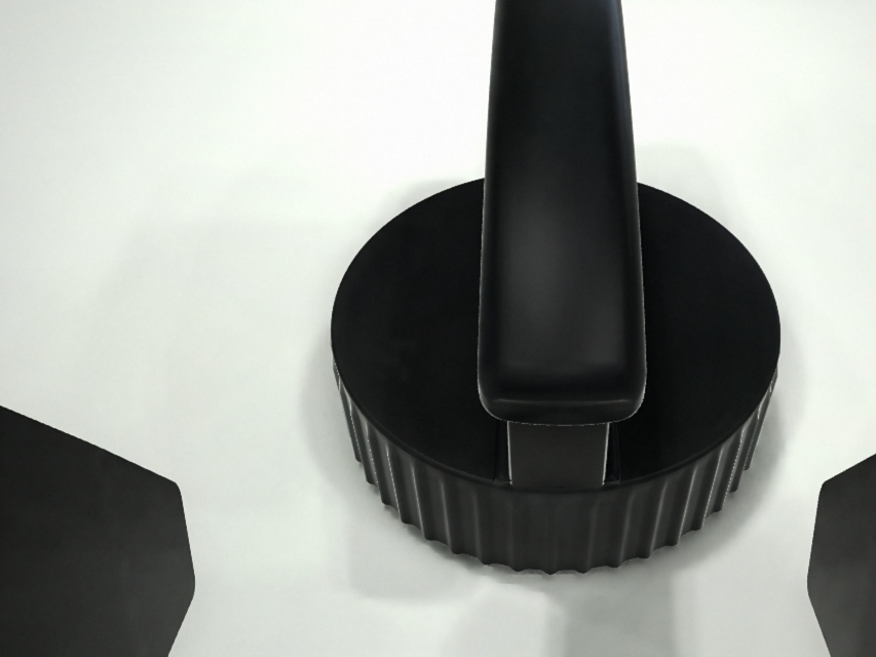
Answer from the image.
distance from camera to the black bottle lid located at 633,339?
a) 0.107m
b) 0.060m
a
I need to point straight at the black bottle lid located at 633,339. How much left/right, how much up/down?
0.013m right; 0.009m up
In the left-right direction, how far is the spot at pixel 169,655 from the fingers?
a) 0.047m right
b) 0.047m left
b
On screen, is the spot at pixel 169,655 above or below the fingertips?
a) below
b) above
a
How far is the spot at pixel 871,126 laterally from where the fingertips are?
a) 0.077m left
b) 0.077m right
b
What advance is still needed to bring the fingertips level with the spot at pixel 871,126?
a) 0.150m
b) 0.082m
a
